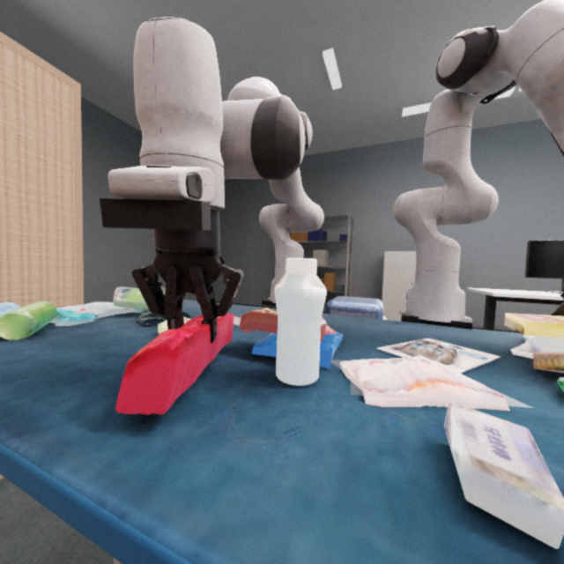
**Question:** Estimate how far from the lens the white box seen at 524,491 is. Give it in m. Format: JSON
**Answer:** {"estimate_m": 0.137}

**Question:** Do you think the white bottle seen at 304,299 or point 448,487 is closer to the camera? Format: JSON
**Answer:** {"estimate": "point 448,487"}

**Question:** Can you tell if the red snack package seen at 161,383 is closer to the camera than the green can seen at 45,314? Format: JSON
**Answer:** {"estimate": true}

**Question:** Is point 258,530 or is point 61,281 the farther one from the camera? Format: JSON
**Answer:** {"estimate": "point 61,281"}

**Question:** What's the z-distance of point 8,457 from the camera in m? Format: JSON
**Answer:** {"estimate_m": 0.190}

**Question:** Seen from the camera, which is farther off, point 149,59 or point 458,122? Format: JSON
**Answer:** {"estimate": "point 458,122"}

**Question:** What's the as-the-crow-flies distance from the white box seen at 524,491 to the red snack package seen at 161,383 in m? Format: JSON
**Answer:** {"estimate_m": 0.257}

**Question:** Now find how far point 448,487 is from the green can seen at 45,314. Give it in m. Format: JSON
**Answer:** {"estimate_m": 0.705}

